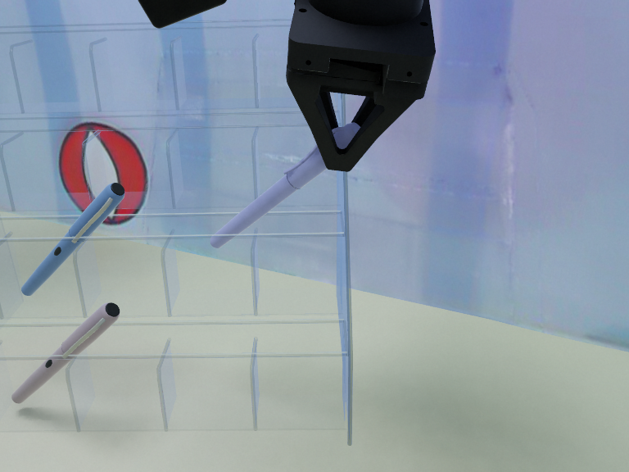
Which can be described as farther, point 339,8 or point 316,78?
point 316,78

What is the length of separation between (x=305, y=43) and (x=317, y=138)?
8.4 cm

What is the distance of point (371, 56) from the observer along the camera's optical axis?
10.66 inches

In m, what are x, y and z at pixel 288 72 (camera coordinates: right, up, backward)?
(-0.013, 0.081, -0.305)

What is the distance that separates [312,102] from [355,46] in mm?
54

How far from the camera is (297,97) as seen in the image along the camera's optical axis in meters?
0.318

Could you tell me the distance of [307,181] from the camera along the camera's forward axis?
382mm

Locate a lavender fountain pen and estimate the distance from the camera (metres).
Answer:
(292,178), 0.382 metres

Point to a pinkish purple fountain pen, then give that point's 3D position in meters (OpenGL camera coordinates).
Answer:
[80, 339], at (-0.148, -0.066, -0.388)

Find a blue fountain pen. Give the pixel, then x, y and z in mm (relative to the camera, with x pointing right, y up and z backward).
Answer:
(104, 209), at (-135, 17, -393)

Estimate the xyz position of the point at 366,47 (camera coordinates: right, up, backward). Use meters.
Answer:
(0.023, 0.082, -0.271)

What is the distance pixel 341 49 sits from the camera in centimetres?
26.9

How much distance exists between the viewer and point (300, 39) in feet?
0.887

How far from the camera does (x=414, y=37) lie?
0.922 feet

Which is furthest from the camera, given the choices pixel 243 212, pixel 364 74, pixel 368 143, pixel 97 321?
pixel 243 212

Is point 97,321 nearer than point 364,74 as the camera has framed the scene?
No

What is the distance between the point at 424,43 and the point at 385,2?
2.5 centimetres

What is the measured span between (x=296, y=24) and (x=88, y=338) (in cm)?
23.8

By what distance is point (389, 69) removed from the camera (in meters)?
0.275

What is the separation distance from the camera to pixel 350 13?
0.282 m
